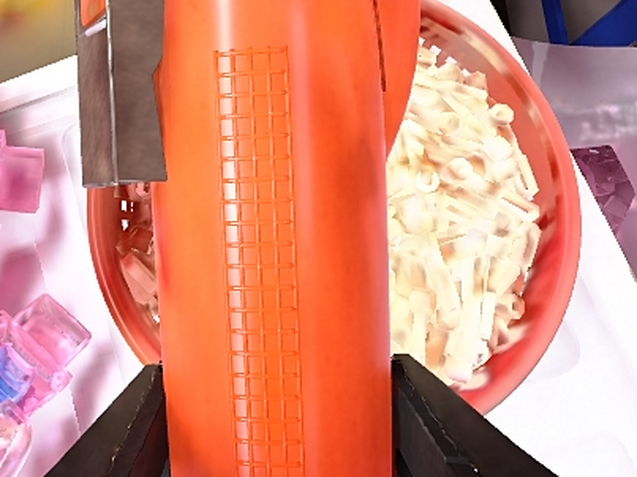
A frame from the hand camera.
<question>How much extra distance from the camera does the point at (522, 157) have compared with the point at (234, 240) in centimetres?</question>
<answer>10.5 cm</answer>
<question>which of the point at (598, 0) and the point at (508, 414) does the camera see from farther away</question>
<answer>the point at (598, 0)</answer>
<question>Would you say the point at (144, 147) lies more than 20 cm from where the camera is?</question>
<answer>nope</answer>
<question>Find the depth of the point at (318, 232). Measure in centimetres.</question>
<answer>7.3 cm</answer>
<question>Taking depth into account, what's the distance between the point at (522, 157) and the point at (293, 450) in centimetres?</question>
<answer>12.9 cm</answer>
